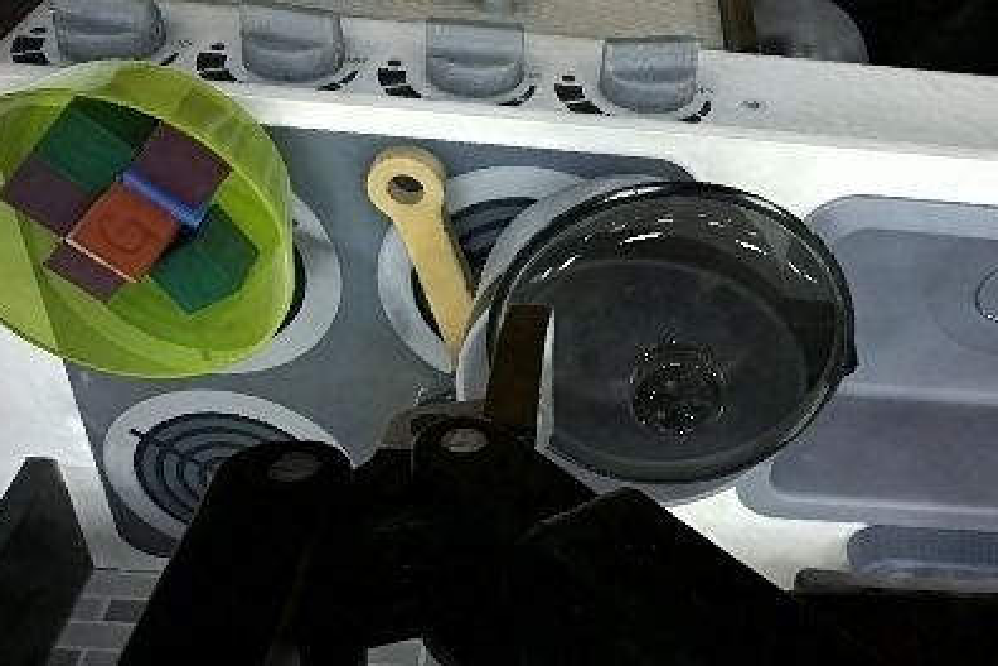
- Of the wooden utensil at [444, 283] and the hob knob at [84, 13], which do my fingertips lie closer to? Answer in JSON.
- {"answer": "wooden utensil"}
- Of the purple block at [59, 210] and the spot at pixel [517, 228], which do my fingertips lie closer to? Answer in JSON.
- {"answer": "spot at pixel [517, 228]"}
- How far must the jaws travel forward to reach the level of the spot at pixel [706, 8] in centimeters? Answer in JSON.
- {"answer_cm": 36.6}
